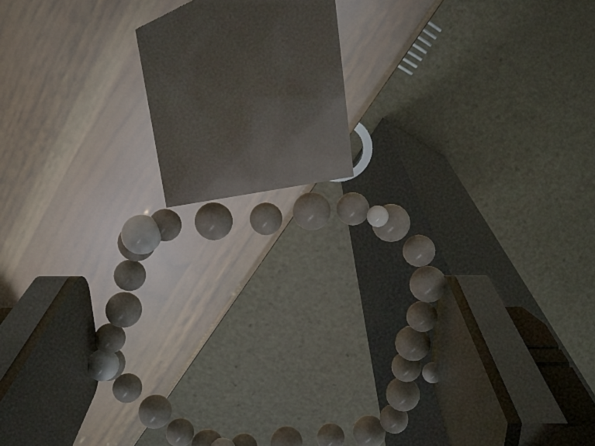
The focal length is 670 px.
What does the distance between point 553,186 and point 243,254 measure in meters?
1.056

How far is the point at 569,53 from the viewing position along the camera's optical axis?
117.0 centimetres

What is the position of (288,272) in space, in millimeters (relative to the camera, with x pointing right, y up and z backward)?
(-19, -100, -1349)

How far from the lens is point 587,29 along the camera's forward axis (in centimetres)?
115.3

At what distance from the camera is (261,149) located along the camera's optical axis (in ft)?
0.313

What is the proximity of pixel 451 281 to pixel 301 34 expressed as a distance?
4.3 cm

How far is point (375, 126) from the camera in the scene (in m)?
1.224

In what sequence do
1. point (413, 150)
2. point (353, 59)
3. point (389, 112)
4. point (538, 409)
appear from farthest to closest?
point (389, 112) → point (413, 150) → point (353, 59) → point (538, 409)

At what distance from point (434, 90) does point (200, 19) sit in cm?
115.6

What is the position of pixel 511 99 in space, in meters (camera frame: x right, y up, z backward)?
(0.386, 0.222, -1.204)

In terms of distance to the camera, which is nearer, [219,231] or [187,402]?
[219,231]

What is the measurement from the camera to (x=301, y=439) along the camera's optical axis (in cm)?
11.9

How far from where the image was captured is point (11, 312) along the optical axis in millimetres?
94

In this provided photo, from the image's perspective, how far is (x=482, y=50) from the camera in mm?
1168

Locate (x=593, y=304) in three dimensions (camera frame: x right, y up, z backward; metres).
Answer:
(0.612, -0.168, -1.380)

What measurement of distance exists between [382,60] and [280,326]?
3.711ft

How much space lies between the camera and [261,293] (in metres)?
1.369

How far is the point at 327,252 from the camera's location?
4.365ft

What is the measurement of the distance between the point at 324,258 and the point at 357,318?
0.514 feet

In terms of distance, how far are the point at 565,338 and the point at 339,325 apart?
1.579 ft

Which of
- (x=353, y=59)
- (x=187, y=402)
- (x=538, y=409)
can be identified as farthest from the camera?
(x=187, y=402)

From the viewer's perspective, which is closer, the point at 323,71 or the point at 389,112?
the point at 323,71

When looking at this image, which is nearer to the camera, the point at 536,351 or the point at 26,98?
the point at 536,351
